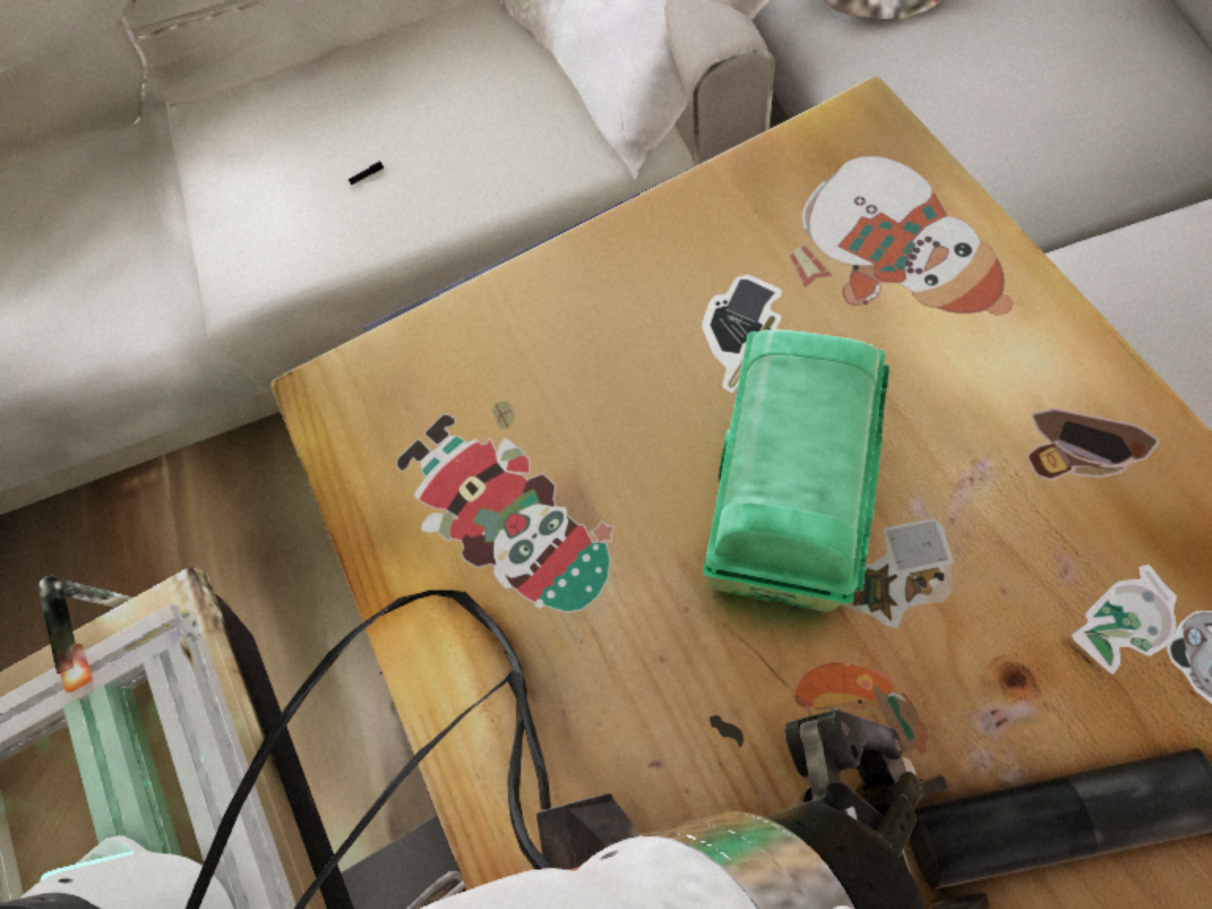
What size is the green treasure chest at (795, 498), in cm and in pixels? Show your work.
Physical span: about 14.3 cm
Edge pixels: (779, 602), (821, 334)
Span in pixels = sqrt((821 - 779)^2 + (602 - 334)^2) = 271 px
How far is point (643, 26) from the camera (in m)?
1.284
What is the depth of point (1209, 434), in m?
0.476
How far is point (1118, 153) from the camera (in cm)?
116.0
